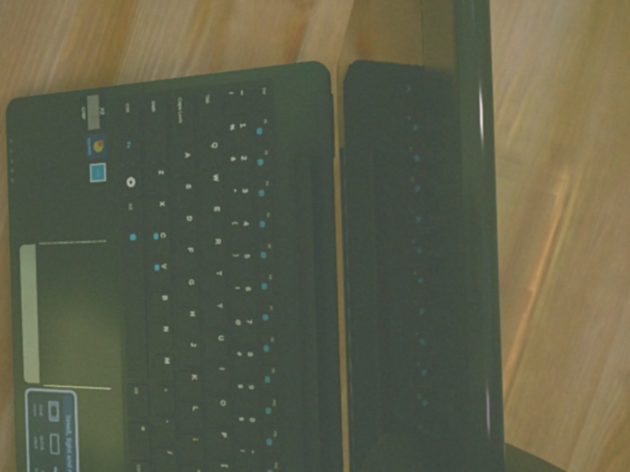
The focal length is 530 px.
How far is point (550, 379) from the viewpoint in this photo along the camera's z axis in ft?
1.056

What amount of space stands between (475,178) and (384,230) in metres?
0.069

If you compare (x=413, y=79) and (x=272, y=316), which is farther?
(x=272, y=316)

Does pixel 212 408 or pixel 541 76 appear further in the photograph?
pixel 541 76

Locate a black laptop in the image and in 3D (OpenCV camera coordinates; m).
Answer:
[148,188], at (-0.093, -0.026, 0.298)

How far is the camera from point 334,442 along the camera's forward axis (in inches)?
10.68

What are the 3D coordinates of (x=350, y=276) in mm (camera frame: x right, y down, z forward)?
(16, 18, 243)

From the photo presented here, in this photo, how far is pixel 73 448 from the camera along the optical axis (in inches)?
12.35

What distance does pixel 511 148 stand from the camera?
0.323 metres

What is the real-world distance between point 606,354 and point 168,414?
0.259m

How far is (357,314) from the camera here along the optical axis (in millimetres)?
223

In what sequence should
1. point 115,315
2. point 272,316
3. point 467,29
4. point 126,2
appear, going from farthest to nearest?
point 126,2 → point 115,315 → point 272,316 → point 467,29

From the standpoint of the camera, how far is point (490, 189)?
8.5 cm

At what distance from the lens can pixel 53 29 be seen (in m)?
0.335

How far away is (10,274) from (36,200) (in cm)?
5.4

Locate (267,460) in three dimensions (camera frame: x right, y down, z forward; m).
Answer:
(-0.025, 0.118, 0.280)

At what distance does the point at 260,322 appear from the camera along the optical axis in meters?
0.282

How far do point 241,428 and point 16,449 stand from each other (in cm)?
15.1
